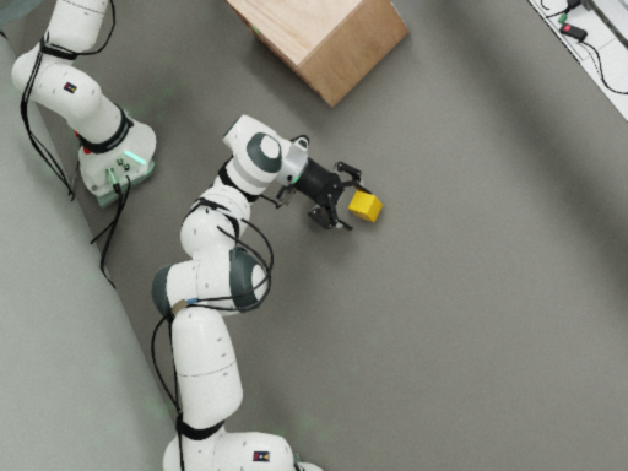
### Estimate depth: the yellow block @ 368,209. Round it.
2.6 m

### How far does the camera sit from the surface at 551,433? Round it.
2.3 m

### What's farther from the viewpoint: the surface at 353,216 or the surface at 4,361?
The surface at 353,216

### Say the depth of the surface at 178,368. Round it.
2.1 m

### distance camera the surface at 334,15
Round it.
2.7 m

### Tell me the distance from the viewpoint to the surface at 145,401. Round it.
2.6 m

### Is the surface at 377,288 in excess of 4 m from the lens? (Y/N)
N

